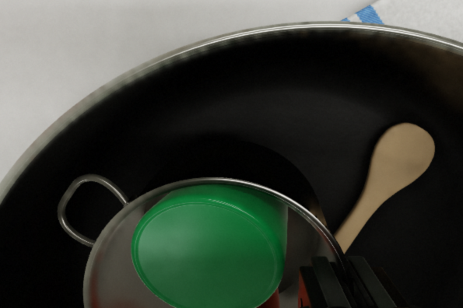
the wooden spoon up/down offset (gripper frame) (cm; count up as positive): 3
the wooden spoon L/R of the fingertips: right
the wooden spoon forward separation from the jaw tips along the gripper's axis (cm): 7
